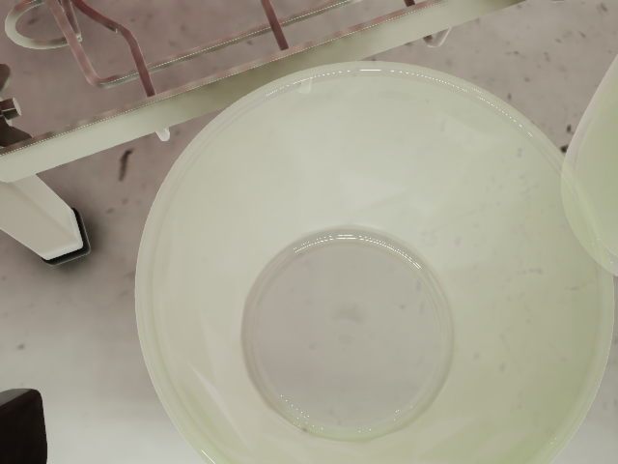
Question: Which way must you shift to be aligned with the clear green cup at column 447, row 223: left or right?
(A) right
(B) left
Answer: (A)

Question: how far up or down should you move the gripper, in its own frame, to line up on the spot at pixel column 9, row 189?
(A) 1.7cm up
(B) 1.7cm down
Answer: (A)

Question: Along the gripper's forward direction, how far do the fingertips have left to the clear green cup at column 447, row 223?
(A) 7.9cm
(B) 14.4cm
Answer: (A)

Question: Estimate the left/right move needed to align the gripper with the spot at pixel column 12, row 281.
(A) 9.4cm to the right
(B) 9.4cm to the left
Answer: (B)

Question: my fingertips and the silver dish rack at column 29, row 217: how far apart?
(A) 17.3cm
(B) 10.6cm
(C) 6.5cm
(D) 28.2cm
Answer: (B)

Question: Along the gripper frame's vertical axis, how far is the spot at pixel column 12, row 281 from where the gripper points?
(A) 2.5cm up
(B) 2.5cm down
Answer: (B)

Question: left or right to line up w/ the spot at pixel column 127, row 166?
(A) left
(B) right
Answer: (A)

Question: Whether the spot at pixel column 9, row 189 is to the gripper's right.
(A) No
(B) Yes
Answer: (A)

